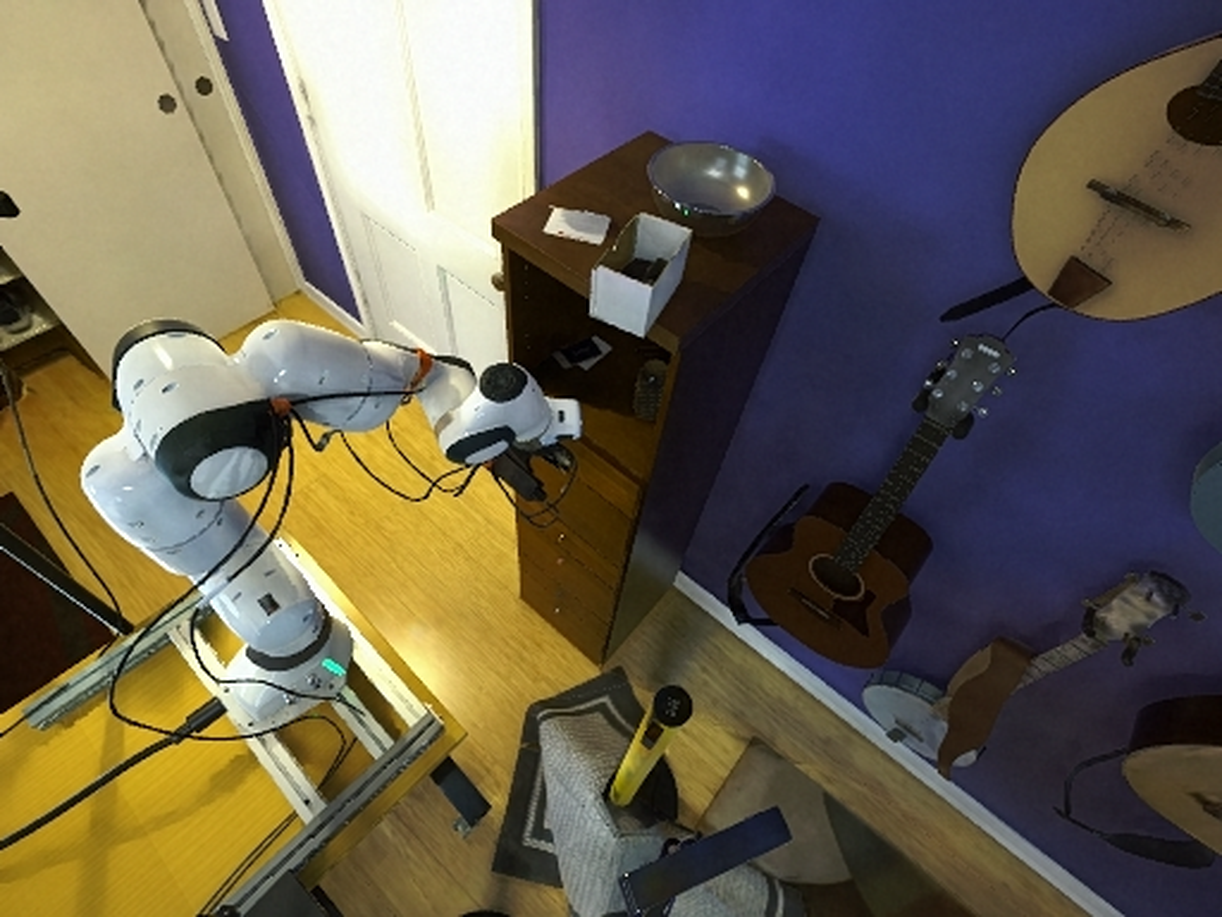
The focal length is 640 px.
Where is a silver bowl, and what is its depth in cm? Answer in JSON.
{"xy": [679, 177], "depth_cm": 104.7}
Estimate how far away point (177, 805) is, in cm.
104.3
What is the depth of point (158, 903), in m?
0.968
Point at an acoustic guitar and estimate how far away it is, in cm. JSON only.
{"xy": [848, 617], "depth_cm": 144.9}
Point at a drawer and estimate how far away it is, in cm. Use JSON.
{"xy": [538, 600], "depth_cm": 204.9}
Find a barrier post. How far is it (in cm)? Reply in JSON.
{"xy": [647, 762], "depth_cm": 126.4}
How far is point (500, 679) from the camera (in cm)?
202.8
